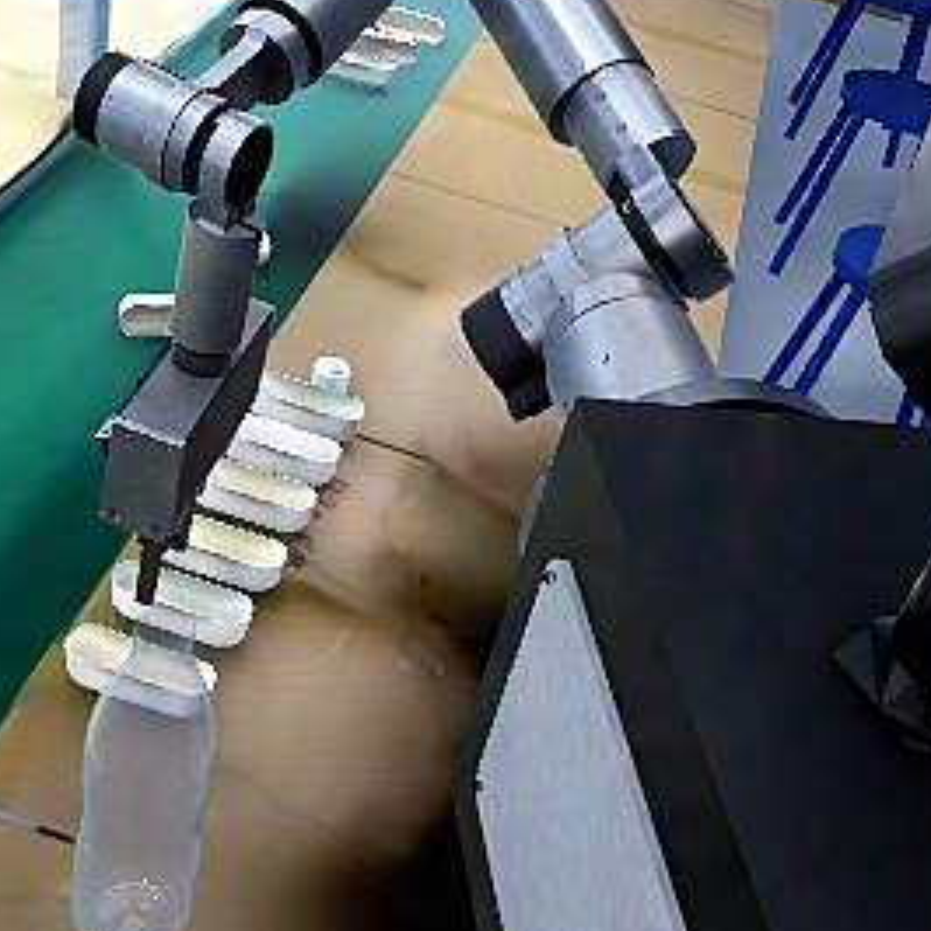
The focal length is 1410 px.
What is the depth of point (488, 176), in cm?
182.0
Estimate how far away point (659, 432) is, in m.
0.527
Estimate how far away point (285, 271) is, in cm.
157.9
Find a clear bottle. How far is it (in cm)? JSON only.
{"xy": [138, 757], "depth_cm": 74.6}
